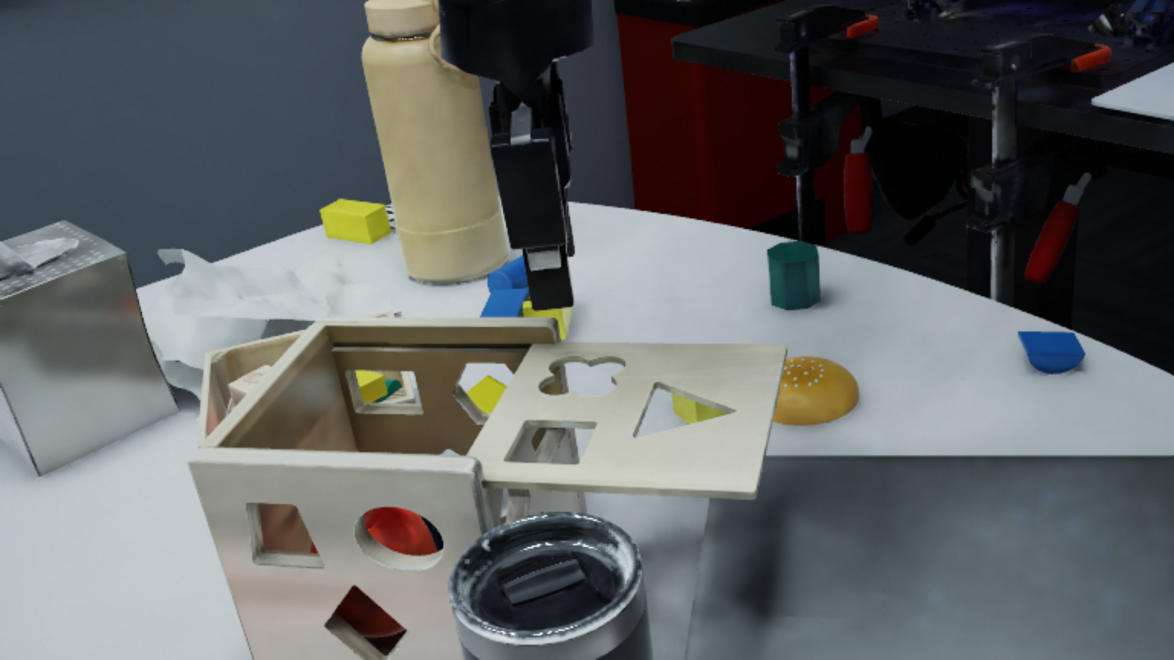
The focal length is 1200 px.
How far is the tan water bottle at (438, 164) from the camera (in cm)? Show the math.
Actual span ≈ 20.7 cm
Opposite edges: (413, 35), (462, 280)
Span in pixels = √((462 - 413)² + (280 - 35)²) = 250 px
Distance = focal length · actual span / span in pixels = 1200 · 20.7 / 250 = 99.4 cm
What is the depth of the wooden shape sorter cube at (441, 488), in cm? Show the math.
Actual span ≈ 25.6 cm
Opposite edges: (195, 488), (757, 488)
Span in pixels = 757 - 195 = 562 px
Distance = focal length · actual span / span in pixels = 1200 · 25.6 / 562 = 54.7 cm
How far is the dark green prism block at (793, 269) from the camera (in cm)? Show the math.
Actual span ≈ 5.3 cm
Opposite edges: (792, 241), (795, 309)
Span in pixels = √((795 - 792)² + (309 - 241)²) = 68 px
Distance = focal length · actual span / span in pixels = 1200 · 5.3 / 68 = 93.5 cm
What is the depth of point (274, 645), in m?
0.589
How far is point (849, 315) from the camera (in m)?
0.886
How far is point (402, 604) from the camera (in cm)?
55.4
